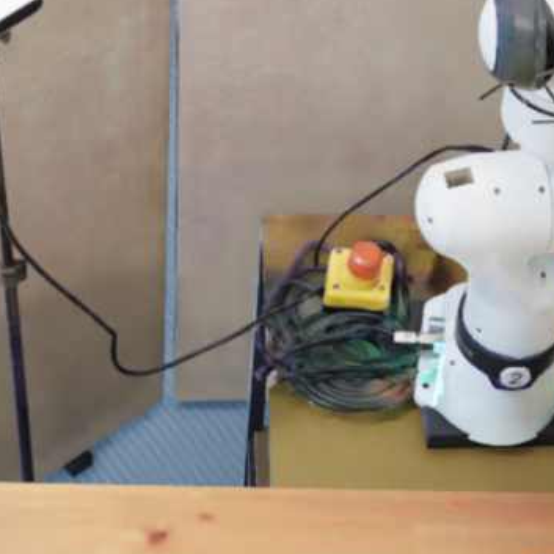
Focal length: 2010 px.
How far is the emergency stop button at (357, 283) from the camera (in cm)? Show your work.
Real span ≈ 8.8 cm
Edge pixels: (354, 312), (362, 242)
Span in pixels = √((362 - 354)² + (312 - 242)²) = 70 px
Distance from the camera = focal length × real span / span in pixels = 2010 × 8.8 / 70 = 252.7 cm
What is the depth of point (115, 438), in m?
3.033
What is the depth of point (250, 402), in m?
2.804
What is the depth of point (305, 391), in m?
2.335
